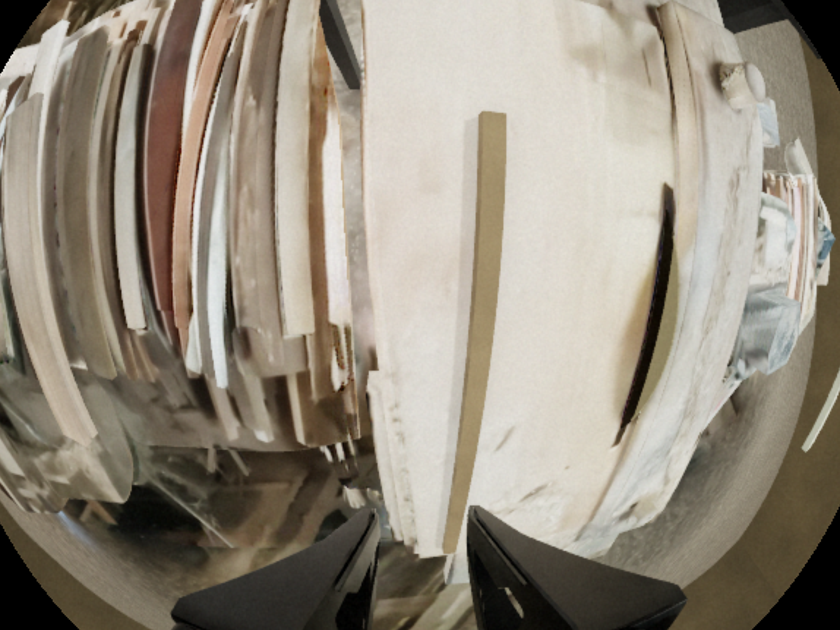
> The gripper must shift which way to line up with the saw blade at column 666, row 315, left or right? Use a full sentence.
Relative to the end effector, the saw blade at column 666, row 315 falls on the right.
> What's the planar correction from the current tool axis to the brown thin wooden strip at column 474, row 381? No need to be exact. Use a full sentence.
The end effector points straight at the brown thin wooden strip at column 474, row 381 after shifting 3 centimeters right and 4 centimeters up.
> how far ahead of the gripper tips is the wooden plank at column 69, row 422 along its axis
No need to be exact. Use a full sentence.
Along the gripper's pointing direction, the wooden plank at column 69, row 422 lies ahead of the fingertips by 8 centimeters.
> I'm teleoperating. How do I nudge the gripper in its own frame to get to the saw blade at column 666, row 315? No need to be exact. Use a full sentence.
Measured from the fingertips in the tool frame, the saw blade at column 666, row 315 lies 15 centimeters right, 7 centimeters up and 6 centimeters forward.
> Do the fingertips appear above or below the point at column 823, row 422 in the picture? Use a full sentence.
The fingertips appear below the point at column 823, row 422 in the picture.
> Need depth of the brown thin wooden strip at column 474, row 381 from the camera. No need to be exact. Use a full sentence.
The camera sees the brown thin wooden strip at column 474, row 381 at a depth of 16 centimeters.
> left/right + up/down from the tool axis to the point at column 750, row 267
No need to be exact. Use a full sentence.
You point straight at the point at column 750, row 267 after moving 24 centimeters right and 10 centimeters up.
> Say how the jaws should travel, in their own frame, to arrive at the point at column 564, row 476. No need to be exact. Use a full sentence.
The fingertips will meet the point at column 564, row 476 after a gripper-frame move of 11 centimeters right, 6 centimeters down and 12 centimeters forward.
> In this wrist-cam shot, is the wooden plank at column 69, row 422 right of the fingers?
No.
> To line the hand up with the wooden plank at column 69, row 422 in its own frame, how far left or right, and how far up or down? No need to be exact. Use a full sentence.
To center the wooden plank at column 69, row 422 on the tool axis, the gripper moves 34 centimeters left and 4 centimeters down.
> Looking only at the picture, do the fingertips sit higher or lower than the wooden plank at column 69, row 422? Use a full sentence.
In the picture, the fingertips appear lower than the wooden plank at column 69, row 422.
